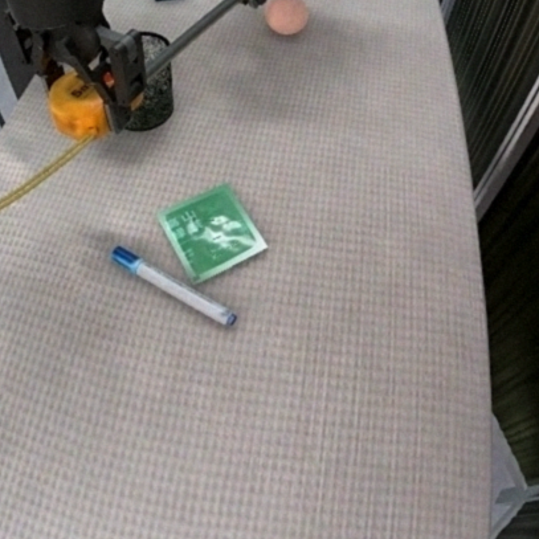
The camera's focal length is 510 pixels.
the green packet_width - 3.3 inches.
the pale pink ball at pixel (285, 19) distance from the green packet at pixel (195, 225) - 13.3 inches.
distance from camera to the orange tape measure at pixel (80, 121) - 15.2 inches.
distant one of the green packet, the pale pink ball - The pale pink ball.
